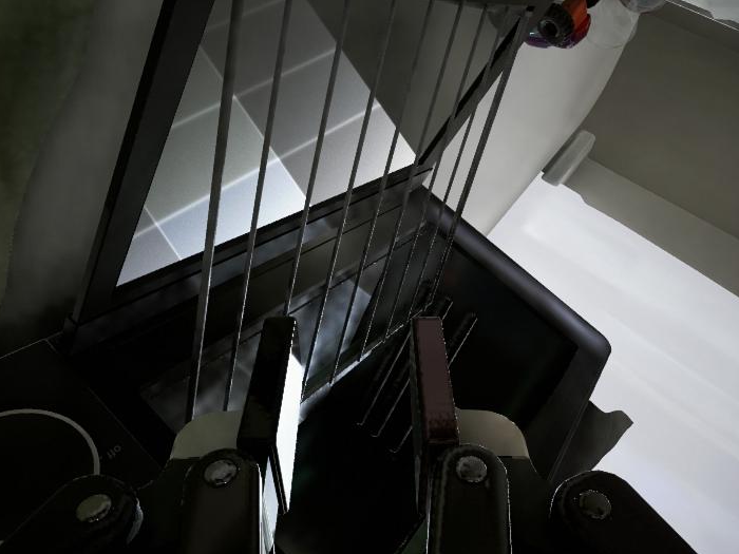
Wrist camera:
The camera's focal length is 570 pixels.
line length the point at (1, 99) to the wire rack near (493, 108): 24.9 cm.
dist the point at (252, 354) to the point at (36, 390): 13.6 cm.
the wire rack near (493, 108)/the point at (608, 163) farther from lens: The point at (608, 163).
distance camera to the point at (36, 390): 19.4 cm.
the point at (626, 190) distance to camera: 103.8 cm.
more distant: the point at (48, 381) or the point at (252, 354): The point at (252, 354).
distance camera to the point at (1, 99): 15.6 cm.
